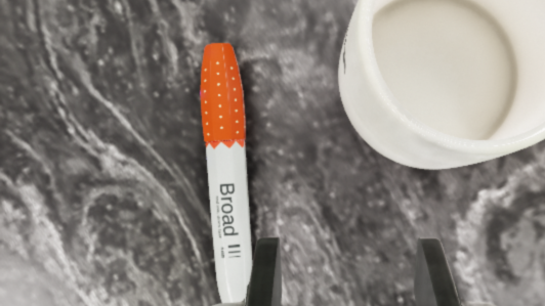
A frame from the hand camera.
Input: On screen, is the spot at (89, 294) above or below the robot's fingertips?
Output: Below.
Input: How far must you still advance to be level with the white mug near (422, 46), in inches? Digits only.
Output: 5.7
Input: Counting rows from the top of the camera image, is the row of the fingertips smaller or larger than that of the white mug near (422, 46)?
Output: Larger.
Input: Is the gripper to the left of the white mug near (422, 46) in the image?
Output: Yes.
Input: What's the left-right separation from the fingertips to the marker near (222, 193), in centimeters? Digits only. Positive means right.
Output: -6.1
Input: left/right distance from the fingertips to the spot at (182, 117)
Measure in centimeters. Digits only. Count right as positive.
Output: -8.6
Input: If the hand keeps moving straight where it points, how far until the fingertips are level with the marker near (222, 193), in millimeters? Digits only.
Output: 102
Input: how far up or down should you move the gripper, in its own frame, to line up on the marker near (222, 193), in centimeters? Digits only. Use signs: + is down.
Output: 3.6
